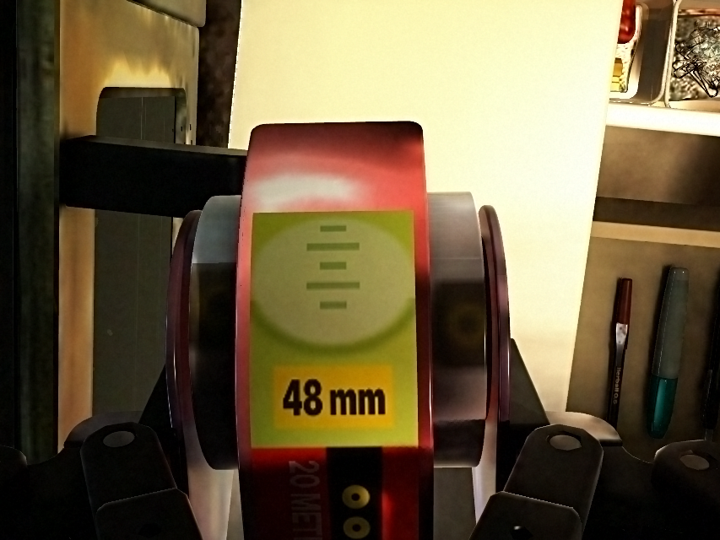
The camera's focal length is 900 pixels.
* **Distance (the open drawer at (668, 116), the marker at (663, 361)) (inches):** 9.4
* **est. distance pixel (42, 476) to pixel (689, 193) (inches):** 54.4
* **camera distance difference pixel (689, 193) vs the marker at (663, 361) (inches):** 27.6
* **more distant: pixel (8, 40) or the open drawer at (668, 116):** open drawer at (668, 116)
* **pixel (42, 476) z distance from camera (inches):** 5.4
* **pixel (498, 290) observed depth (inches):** 5.7
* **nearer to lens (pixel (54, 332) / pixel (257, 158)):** pixel (257, 158)
